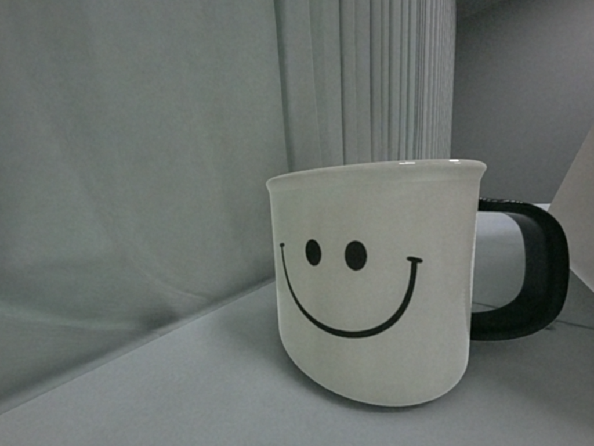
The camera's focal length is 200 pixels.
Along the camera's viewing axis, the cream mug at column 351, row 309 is 2.6 inches out.
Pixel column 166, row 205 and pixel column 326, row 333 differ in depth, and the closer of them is pixel column 326, row 333.
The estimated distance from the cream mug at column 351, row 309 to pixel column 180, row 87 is 6.1 inches.
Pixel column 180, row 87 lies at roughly 4.9 inches from the camera.
